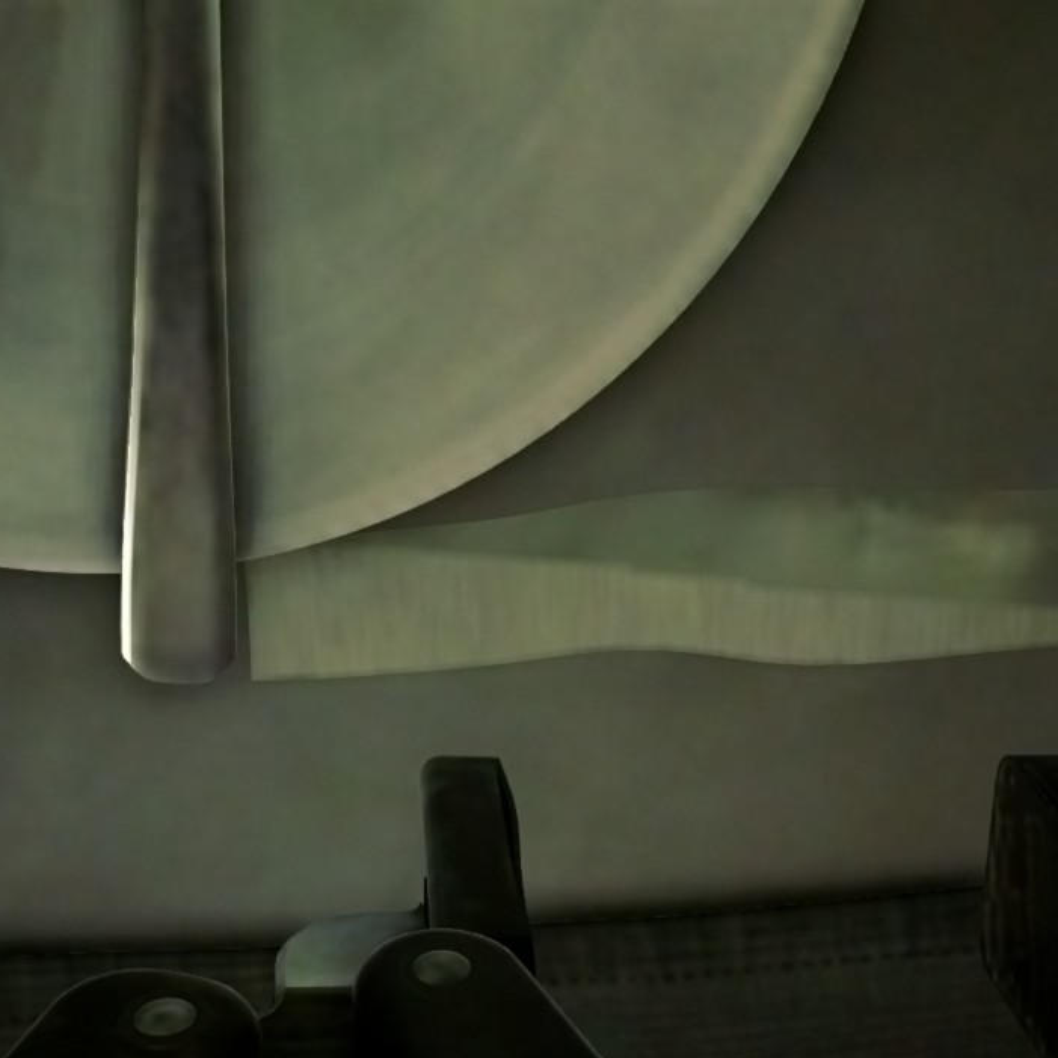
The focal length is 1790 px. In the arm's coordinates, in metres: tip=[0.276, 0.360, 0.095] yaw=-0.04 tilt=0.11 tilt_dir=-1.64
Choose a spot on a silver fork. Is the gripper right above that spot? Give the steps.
Silver fork: pixel (177, 204)
Where the gripper would land: (603, 468)
Gap right in the image ≈ -0.058 m
Gap up in the image ≈ 0.045 m
Image right, in the arm's axes = (cos(yaw), sin(yaw)) = (cos(-0.04), sin(-0.04)) = (0.999, -0.040)
Image up, in the arm's axes = (-sin(yaw), cos(yaw)) = (0.040, 0.999)
Move = gap right * image right + gap up * image up = -0.058 * (0.999, -0.040) + 0.045 * (0.040, 0.999) = (-0.056, 0.047) m
New position = tip + move = (0.276, 0.360) + (-0.056, 0.047) = (0.220, 0.407) m
Length of the move = sqrt((-0.056)^2 + 0.047^2) = 0.073 m
Lined up (within 0.02 m)? 0.073 >= 0.02, so no
